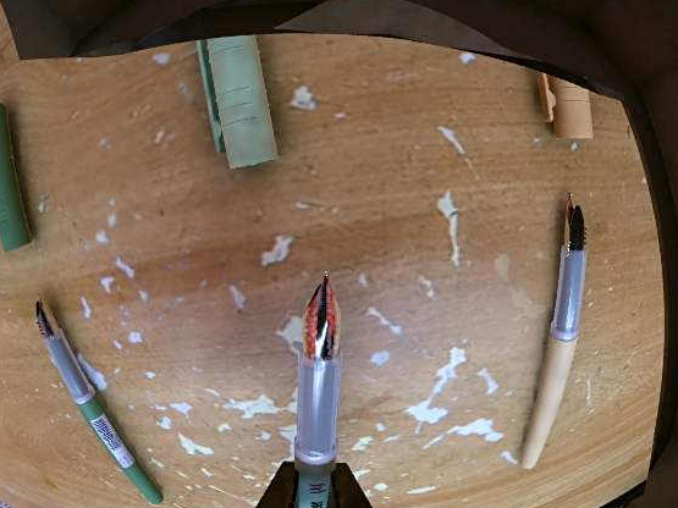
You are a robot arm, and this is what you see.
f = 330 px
Prompt: In gripper coordinates, how is the light green pen cap at (227, 64) offset from the fingertips?
Response: 0.022 m to the left, 0.113 m up and 0.014 m forward to reach the light green pen cap at (227, 64).

Prompt: How far must the jaws travel forward to reach the level of the dark green pen at (119, 449)?
Response: The dark green pen at (119, 449): 0.024 m.

Prompt: how much to nudge the hand left or right for the dark green pen at (119, 449)
Response: About 0.092 m to the left.

